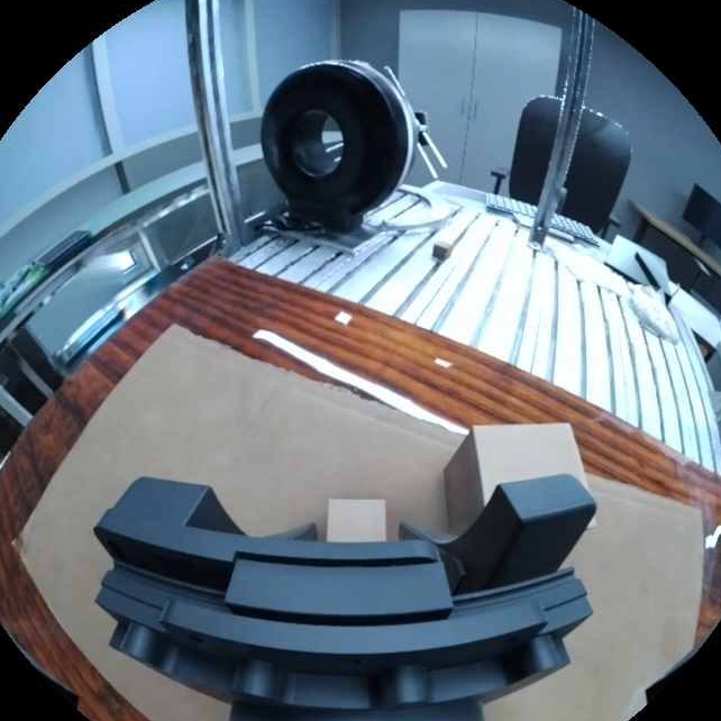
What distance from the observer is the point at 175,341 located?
251mm

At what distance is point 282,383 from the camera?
22.4 cm

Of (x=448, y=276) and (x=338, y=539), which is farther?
(x=448, y=276)

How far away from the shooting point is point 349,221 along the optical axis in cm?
39.0

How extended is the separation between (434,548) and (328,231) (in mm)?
433

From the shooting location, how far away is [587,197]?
0.830m

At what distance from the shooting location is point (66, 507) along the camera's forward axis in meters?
0.135

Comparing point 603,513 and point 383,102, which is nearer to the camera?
point 603,513

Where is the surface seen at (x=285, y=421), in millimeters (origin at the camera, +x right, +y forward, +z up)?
(-52, 201, -42)

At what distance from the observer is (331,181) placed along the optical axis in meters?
0.349

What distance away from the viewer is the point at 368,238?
393 millimetres

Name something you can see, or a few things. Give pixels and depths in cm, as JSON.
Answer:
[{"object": "crumpled white mound", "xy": [653, 297], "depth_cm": 33.0}, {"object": "black angular slab", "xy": [649, 268], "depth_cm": 38.8}, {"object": "crumpled white sheet", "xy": [583, 267], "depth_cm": 39.0}]

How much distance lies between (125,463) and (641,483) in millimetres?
428

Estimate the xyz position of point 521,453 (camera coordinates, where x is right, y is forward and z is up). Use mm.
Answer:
(76, 122, -43)

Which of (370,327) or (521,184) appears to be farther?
(521,184)

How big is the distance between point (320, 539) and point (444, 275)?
31.0 cm

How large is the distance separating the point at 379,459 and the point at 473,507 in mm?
76

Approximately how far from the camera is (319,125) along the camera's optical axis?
1.193ft
